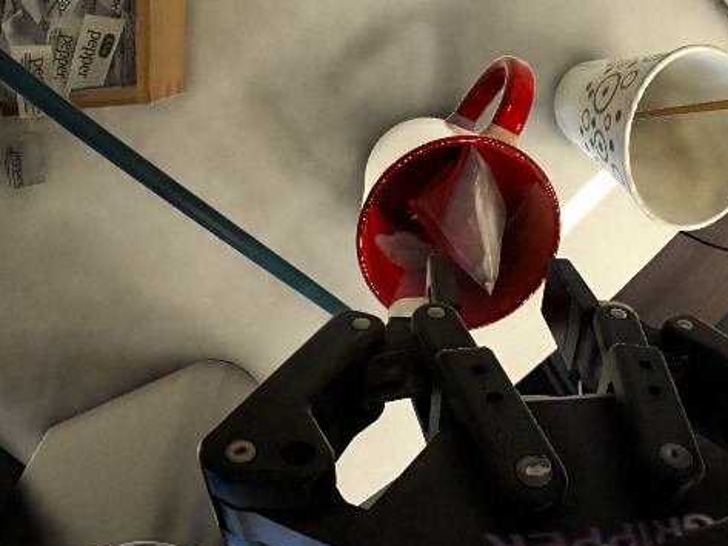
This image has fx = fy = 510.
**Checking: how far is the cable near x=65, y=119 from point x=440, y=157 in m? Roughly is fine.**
~0.21 m

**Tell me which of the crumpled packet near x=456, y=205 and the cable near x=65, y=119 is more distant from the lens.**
the crumpled packet

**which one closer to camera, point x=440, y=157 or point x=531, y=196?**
point x=531, y=196

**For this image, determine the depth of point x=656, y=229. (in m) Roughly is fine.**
~0.34 m

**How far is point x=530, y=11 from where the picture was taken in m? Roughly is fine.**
~0.27 m

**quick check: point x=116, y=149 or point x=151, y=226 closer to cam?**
point x=116, y=149

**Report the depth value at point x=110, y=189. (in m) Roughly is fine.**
~0.31 m

